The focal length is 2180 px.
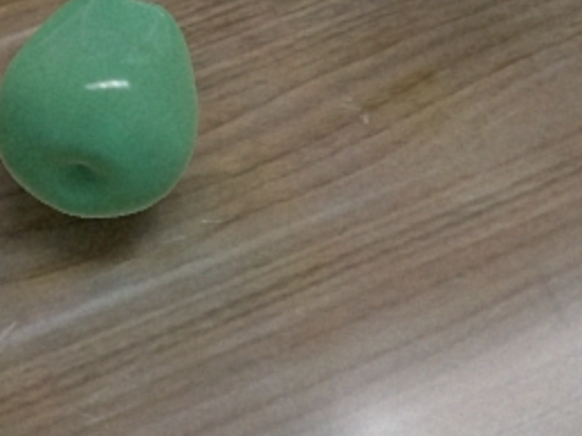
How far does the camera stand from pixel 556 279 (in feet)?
2.503

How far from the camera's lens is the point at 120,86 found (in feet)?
2.323

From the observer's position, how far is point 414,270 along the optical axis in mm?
762

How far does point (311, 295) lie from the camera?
75.8cm

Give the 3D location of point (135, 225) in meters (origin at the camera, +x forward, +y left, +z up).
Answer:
(0.765, 0.054, -0.003)

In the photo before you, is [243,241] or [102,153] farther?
[243,241]

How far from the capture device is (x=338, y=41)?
2.608 ft

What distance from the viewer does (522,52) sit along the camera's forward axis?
31.34 inches

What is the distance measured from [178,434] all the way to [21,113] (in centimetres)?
12.1

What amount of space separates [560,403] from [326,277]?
9.2 cm

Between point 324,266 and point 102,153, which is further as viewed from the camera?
point 324,266

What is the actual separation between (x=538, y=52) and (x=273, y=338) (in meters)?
0.147

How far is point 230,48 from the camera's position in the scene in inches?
31.20

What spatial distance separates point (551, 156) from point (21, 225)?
190mm

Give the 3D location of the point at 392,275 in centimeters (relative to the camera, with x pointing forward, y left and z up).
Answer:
(76.1, -3.5, -2.0)

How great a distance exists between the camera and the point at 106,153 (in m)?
0.711

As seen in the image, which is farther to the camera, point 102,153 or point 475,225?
point 475,225
